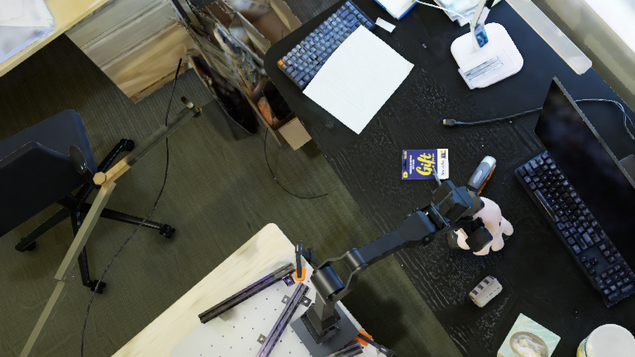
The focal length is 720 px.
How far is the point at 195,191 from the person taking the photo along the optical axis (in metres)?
3.052

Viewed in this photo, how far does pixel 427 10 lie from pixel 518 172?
0.614 meters

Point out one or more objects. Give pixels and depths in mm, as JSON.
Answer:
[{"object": "white desk lamp", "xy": [489, 39], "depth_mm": 2198}, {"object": "monitor", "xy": [569, 127], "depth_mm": 1749}, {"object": "white paper sheet", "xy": [365, 88], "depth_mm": 2226}, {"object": "keyboard", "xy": [325, 34], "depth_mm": 2283}]

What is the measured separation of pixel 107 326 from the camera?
293.2 centimetres

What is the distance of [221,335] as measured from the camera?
203.6 cm

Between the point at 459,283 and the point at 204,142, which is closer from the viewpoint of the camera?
the point at 459,283

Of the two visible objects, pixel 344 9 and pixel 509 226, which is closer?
pixel 509 226

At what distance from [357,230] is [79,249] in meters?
1.319

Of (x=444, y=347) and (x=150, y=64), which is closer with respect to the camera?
(x=444, y=347)

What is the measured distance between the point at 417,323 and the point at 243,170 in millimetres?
960

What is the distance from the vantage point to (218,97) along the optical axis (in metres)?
3.009

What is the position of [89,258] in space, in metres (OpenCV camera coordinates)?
(-0.962, 0.337, 3.049)

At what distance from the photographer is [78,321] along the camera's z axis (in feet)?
9.728

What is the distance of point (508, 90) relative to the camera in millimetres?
2143

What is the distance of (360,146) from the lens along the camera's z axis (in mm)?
2180

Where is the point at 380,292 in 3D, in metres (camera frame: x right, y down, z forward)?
(0.241, 0.434, 2.754)

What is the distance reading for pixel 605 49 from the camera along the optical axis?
222.8 centimetres

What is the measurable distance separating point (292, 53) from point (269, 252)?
0.642 metres
